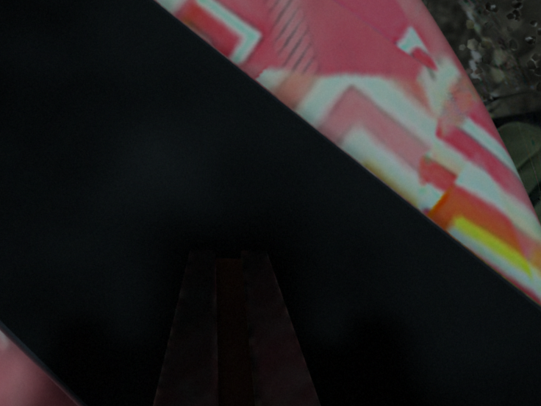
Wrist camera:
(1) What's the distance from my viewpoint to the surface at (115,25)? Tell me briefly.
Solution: The camera is 0.140 m from the surface at (115,25).
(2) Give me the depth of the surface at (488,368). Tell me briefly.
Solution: I'd say 0.125 m.
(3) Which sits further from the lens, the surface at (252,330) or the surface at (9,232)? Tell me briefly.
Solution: That would be the surface at (9,232).
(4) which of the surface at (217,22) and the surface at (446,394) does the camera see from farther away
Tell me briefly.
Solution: The surface at (217,22), by depth.
